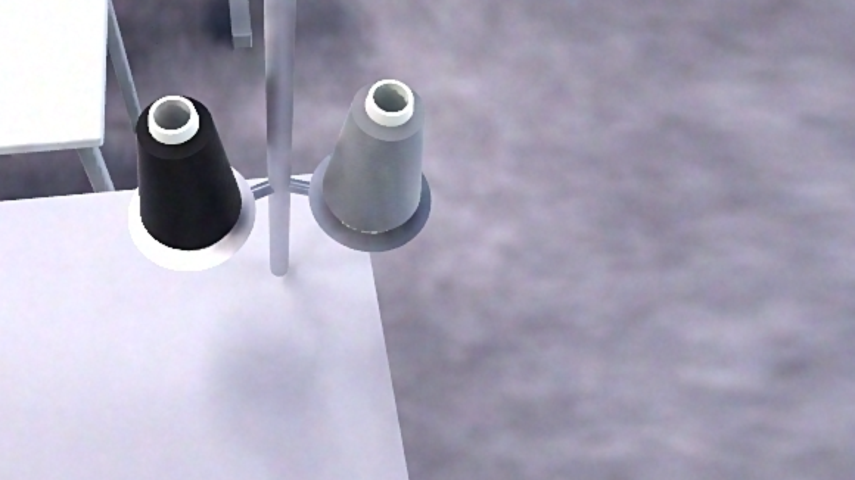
Is the grey thread cone at (364,175)'s width bigger than 1 inch? -> yes
What's the minimum gripper opening that fits around the black thread cone at (187,200)? -> ~2 inches
What's the camera depth reading for the grey thread cone at (364,175)? -> ~18 inches
Quick one: depth of the black thread cone at (187,200)? -> ~17 inches
